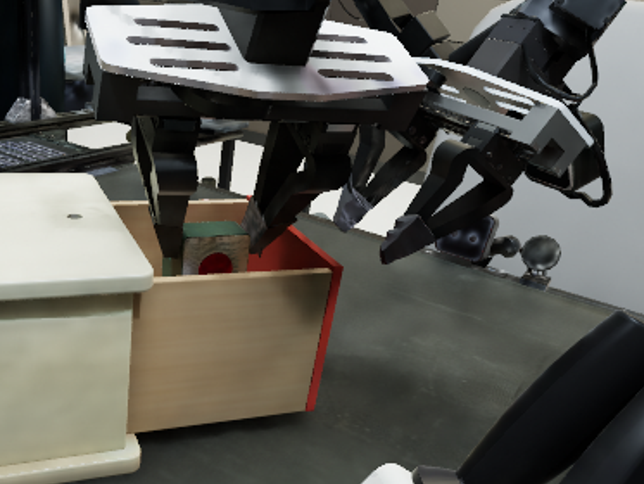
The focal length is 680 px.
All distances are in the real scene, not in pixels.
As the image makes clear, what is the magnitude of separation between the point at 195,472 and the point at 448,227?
8.26 inches

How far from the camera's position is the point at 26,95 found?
34.52 inches

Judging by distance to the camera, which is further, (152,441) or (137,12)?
(152,441)

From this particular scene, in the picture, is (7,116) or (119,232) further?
(7,116)

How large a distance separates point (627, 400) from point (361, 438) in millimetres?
262

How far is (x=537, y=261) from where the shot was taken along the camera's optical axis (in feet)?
2.144

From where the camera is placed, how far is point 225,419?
35.1 centimetres

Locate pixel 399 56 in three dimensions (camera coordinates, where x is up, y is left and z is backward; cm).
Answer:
(8.5, -3.3, -33.6)

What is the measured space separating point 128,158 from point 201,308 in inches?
22.22

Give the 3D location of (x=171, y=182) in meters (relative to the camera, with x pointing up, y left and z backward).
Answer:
(0.026, 0.065, -0.290)

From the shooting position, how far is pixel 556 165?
15.83 inches

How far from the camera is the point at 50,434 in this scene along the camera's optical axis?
292 mm

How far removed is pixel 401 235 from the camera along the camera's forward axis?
1.387 ft

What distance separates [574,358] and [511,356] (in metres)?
0.384

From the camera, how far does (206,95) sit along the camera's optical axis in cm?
27.2

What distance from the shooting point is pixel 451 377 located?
466mm

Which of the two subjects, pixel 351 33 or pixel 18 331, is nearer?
pixel 18 331
